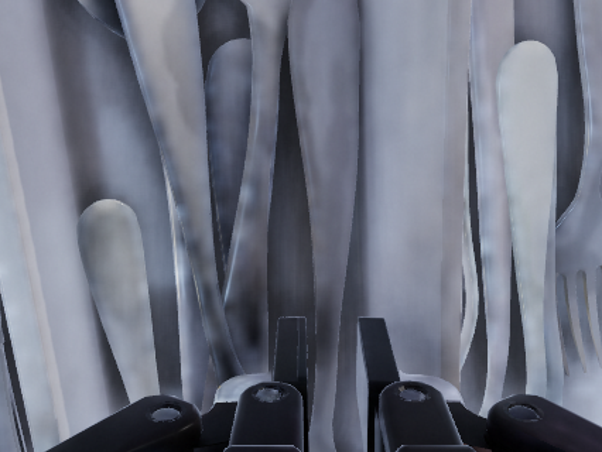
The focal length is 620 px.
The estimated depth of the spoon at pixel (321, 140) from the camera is 15.6 centimeters.
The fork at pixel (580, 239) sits 18.9 centimeters from the camera.
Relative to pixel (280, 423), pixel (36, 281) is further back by 2.3 centimeters.
